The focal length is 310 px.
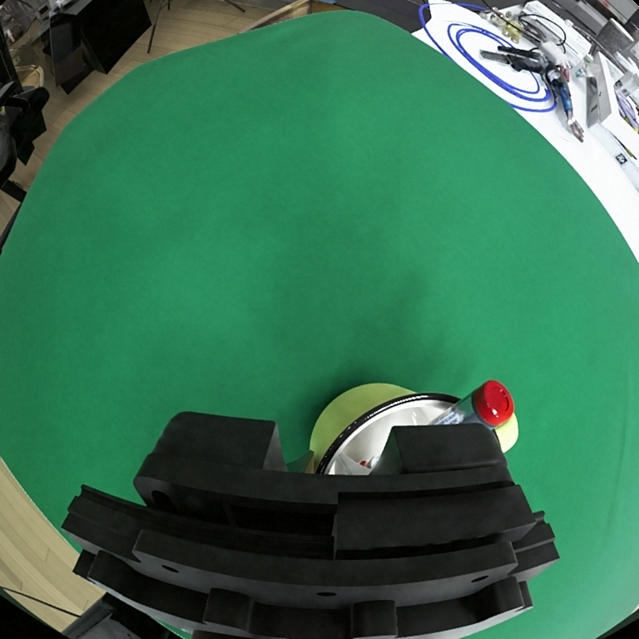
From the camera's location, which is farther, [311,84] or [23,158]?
[23,158]

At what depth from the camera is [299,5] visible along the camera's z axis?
576 mm

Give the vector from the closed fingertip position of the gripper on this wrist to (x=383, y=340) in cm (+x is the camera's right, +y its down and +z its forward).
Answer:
(4.4, -5.7, 6.7)

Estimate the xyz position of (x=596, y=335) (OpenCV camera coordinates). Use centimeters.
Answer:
(29.9, 1.8, 23.7)

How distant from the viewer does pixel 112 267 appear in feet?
0.678

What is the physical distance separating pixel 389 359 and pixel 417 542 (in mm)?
191

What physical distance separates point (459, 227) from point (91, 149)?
0.348 m

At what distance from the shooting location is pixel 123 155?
0.211 meters

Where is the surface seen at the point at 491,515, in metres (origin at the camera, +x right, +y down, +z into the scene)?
(0.024, 0.027, 0.032)

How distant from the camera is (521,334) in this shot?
229mm

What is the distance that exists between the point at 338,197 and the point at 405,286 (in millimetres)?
86

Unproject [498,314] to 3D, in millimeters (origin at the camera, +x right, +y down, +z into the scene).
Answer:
(151, -4, 229)

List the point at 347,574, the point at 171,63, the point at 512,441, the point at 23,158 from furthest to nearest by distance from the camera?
the point at 23,158
the point at 171,63
the point at 512,441
the point at 347,574

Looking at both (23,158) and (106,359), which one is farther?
(23,158)

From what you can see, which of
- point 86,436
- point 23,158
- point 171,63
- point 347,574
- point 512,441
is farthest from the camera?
point 23,158

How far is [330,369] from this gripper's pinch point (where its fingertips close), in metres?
0.072

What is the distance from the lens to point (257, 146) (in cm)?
22.7

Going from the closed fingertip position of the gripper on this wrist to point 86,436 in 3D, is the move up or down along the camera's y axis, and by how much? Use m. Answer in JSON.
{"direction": "down", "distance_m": 0.024}

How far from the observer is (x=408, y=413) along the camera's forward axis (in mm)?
200

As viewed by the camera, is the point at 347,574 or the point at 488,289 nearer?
the point at 347,574

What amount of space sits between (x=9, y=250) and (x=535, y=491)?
57.5cm

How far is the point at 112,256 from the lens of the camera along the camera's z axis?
0.207 metres

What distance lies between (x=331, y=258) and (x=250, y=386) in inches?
4.27

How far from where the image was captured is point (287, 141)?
0.751 feet

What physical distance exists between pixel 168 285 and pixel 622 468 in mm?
551

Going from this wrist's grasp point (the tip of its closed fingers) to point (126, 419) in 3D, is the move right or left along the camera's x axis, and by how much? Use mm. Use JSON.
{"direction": "left", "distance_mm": 150}

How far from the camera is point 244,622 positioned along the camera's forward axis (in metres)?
0.025
